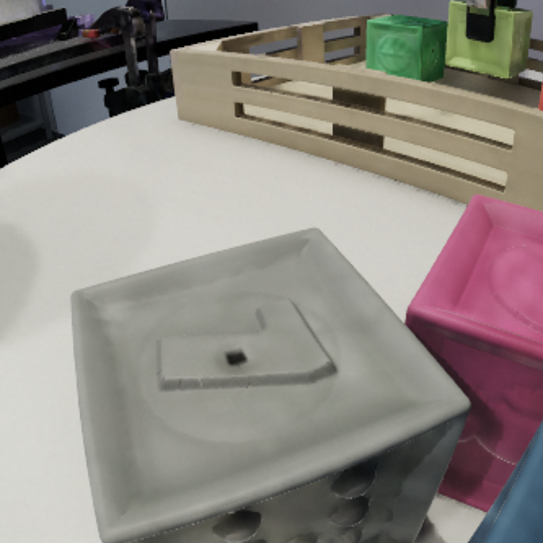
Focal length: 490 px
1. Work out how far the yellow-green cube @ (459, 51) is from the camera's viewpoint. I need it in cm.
34.3
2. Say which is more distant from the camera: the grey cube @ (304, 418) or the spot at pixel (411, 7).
spot at pixel (411, 7)
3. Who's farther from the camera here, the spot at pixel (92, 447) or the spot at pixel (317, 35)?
spot at pixel (317, 35)
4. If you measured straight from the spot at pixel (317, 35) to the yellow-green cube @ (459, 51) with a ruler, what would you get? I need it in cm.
12.6
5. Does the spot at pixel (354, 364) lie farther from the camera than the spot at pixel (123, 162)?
no
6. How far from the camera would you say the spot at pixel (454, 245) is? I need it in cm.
9.9
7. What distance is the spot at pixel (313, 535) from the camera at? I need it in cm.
7.9
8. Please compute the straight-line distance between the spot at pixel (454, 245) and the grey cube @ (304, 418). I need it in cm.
5.2
